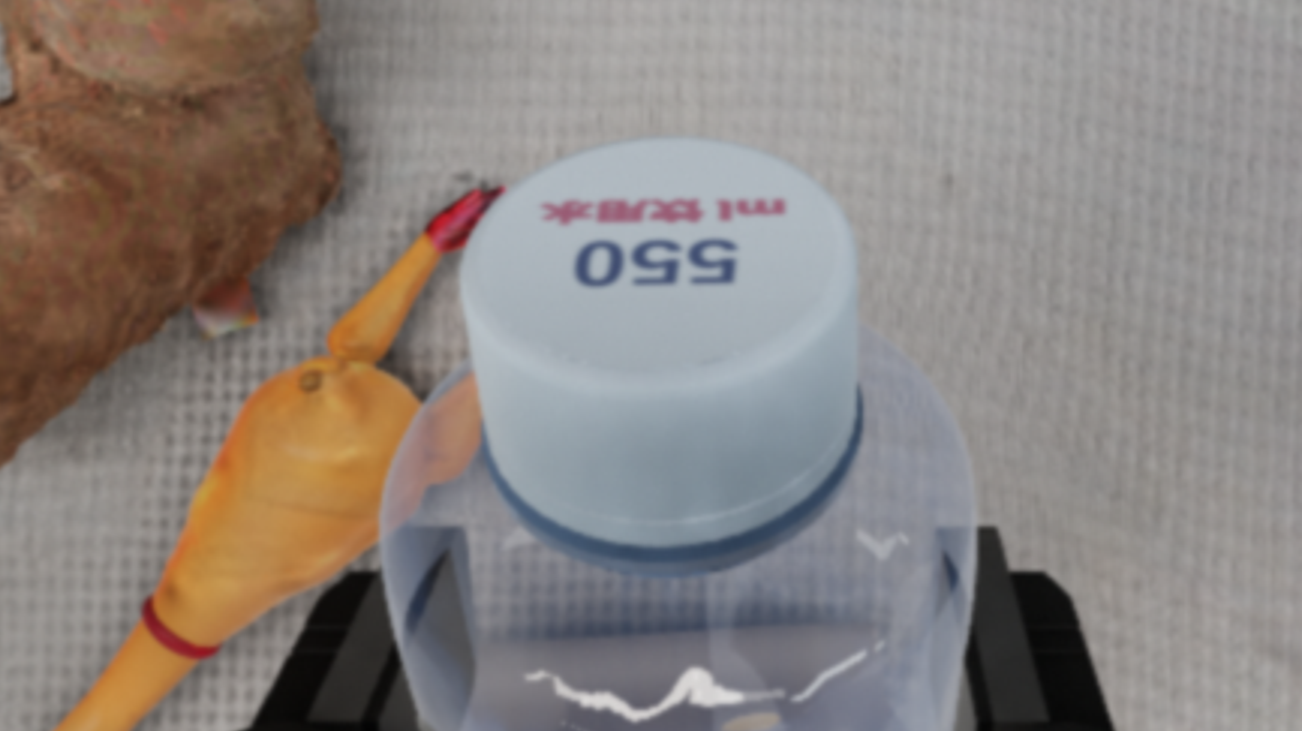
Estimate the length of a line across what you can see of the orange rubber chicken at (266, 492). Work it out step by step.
Real span ≈ 6.4 cm
Edge pixels: (216, 459), (360, 553)
Apparent span = sqrt((360 - 216)^2 + (553 - 459)^2) = 172 px
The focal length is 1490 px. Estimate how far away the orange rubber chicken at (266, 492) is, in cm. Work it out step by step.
Distance = focal length * real span / apparent span = 1490 * 6.4 / 172 = 55.4 cm
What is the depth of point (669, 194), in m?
0.13
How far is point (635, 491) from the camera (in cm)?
11.6
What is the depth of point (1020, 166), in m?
0.61
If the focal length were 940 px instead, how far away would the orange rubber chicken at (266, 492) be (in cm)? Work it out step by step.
Distance = focal length * real span / apparent span = 940 * 6.4 / 172 = 35.0 cm
